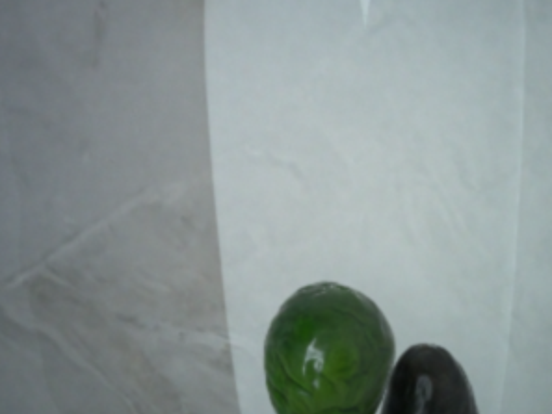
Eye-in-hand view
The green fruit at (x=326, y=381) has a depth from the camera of 18.5 cm.
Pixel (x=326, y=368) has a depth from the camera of 18.4 cm.
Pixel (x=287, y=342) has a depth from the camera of 19.4 cm.
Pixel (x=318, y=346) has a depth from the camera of 18.6 cm.
